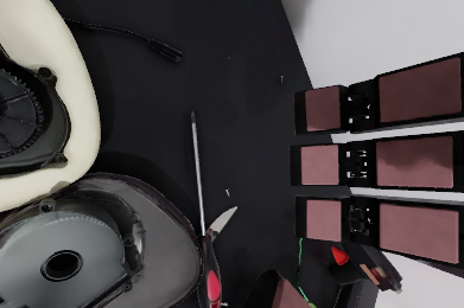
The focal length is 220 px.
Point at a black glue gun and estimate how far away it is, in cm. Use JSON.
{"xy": [360, 261], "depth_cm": 37.4}
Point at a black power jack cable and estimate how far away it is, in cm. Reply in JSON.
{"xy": [153, 43], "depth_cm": 23.3}
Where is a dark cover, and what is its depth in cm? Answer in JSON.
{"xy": [110, 276], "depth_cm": 19.6}
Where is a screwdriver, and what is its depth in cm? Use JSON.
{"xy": [213, 306], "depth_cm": 27.7}
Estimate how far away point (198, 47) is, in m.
0.267
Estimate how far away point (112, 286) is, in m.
0.198
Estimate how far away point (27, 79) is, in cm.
16.6
